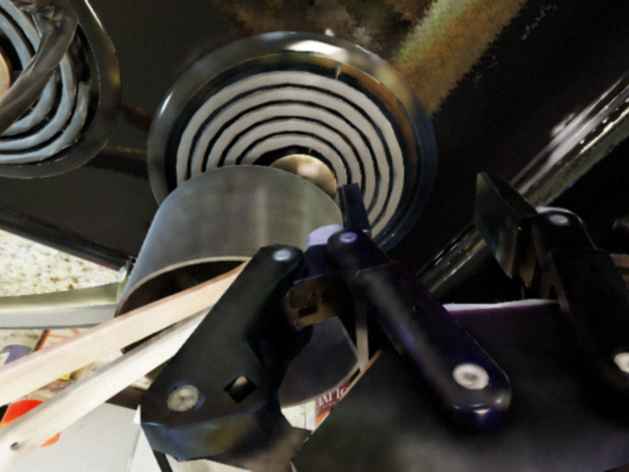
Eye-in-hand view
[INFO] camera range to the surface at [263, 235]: 27.5 centimeters
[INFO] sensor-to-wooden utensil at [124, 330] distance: 28.3 centimeters
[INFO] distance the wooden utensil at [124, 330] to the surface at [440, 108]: 27.2 centimeters
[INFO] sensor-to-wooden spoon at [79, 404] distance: 29.5 centimeters
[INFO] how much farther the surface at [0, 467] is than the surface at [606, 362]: 20.6 centimeters
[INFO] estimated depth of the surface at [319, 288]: 11.8 centimeters
